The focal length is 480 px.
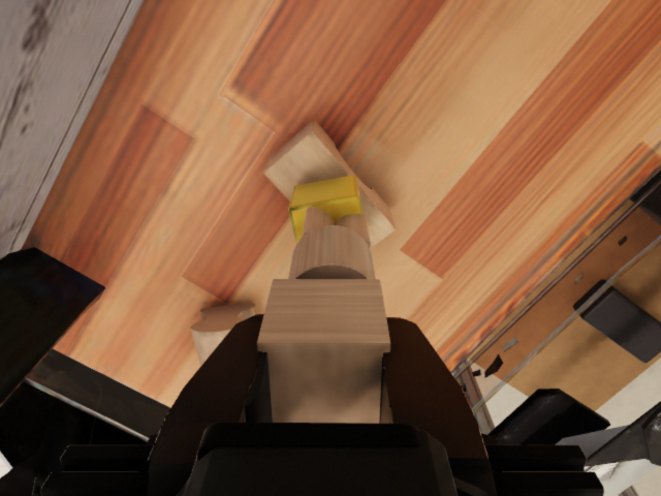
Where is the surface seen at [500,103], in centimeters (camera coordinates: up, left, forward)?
(6.9, -8.2, 22.9)

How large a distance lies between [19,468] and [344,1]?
16.92 inches

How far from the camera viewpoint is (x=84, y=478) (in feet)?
0.273

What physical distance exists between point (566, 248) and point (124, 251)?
0.793 ft

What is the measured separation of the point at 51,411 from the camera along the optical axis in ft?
1.407

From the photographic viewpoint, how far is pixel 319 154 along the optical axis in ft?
0.690

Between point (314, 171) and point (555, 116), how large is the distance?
0.121m

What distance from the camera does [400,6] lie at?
8.34 inches

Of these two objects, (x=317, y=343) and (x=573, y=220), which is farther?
(x=573, y=220)

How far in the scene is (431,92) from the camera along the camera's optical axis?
0.745 ft

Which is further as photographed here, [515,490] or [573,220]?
[573,220]

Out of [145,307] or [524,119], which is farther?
[145,307]

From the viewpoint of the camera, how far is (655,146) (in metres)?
0.237

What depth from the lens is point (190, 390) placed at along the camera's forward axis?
9.3cm

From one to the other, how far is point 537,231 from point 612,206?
40 millimetres

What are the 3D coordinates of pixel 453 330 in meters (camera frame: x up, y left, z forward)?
(-0.049, -0.073, 0.284)

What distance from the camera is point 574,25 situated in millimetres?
214

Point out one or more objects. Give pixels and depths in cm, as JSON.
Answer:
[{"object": "long plain wooden block", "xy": [312, 157], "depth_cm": 21.1}, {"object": "yellow block", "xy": [341, 193], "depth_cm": 19.3}]
